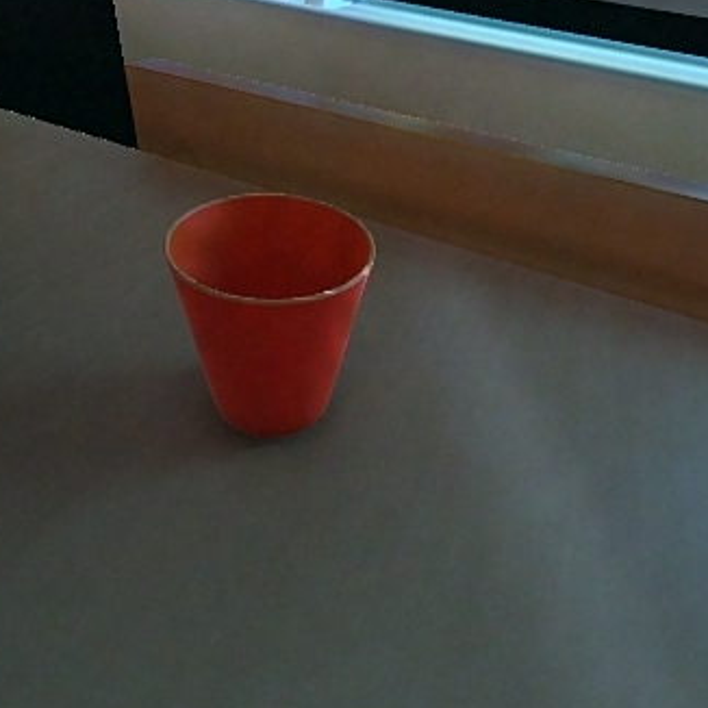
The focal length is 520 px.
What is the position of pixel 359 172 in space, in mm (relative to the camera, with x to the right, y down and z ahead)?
(3, -133, 377)

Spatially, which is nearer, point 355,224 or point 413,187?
point 355,224

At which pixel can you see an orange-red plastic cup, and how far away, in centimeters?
(281, 342), 17.7 centimeters

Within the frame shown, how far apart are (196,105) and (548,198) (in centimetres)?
27.2

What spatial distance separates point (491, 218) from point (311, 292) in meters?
0.180

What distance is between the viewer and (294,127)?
1.231 feet

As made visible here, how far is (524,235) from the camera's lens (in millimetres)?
358

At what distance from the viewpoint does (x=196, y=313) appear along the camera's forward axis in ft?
0.581

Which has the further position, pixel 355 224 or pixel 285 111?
pixel 285 111

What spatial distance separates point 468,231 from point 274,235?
0.625 ft

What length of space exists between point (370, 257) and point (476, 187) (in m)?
0.197

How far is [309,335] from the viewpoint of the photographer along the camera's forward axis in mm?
179

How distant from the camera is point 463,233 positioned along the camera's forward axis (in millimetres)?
374

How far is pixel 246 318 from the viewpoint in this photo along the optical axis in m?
0.167

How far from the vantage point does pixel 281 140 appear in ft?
1.265

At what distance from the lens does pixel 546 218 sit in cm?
34.5

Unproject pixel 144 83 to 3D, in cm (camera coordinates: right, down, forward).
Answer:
(-16.7, -21.4, 40.2)
